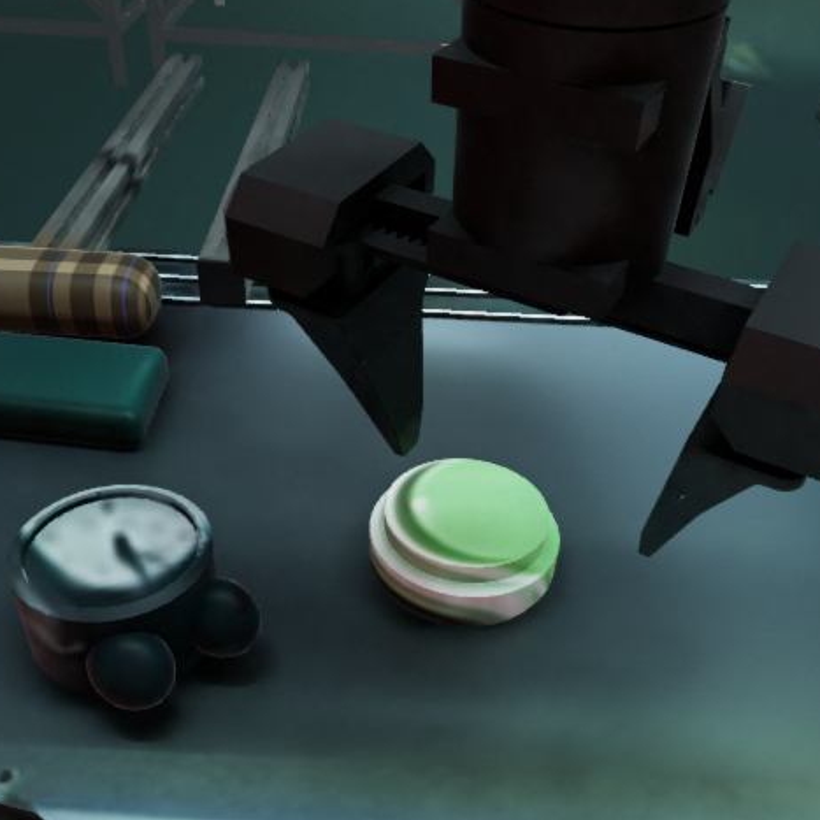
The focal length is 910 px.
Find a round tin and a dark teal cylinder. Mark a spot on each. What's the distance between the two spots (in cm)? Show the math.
Round tin: at (453, 561), depth ≈ 37.2 cm
Dark teal cylinder: at (146, 617), depth ≈ 32.5 cm
Difference across the image ≈ 11.3 cm
Depth difference = 37.2 − 32.5 = 4.7 cm
Distance = √(difference across the image² + depth difference²) = √(11.3² + 4.7²) = 12.2 cm
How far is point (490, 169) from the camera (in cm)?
20.8
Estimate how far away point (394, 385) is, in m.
0.298
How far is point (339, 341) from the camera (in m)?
0.270
